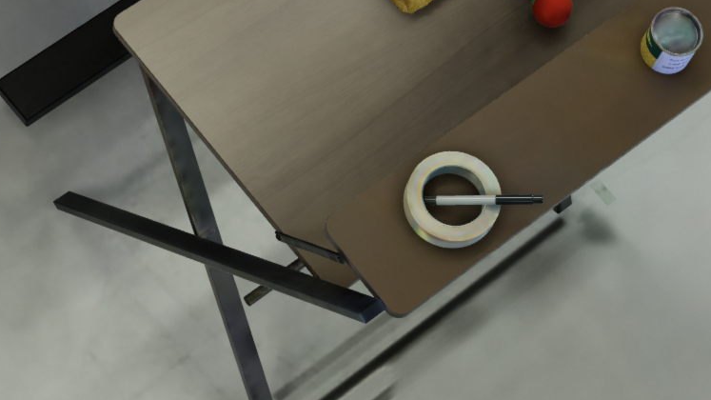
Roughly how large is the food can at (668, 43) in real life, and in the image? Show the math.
Real size ≈ 8.4 cm
Edge pixels: (652, 68), (689, 12)
Apparent size = √((689 − 652)² + (68 − 12)²) = 67 px
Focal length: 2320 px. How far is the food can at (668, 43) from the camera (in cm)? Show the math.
Depth = focal length × real size ÷ apparent size = 2320 × 8.4 ÷ 67 = 290.9 cm
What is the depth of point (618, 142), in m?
2.82
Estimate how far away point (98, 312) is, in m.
3.45
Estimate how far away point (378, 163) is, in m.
2.88
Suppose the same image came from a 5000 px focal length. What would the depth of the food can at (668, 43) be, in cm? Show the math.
Depth = focal length × real size ÷ apparent size = 5000 × 8.4 ÷ 67 = 626.9 cm
